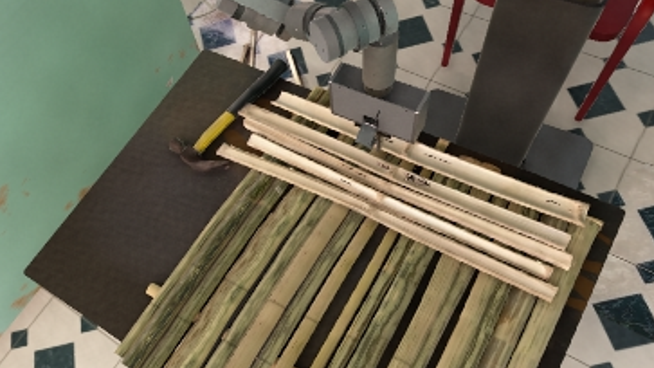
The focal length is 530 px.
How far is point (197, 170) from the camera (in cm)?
106.8
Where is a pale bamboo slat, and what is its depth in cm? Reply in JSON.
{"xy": [274, 119], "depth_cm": 105.8}
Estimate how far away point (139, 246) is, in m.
1.01
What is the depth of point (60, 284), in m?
1.01
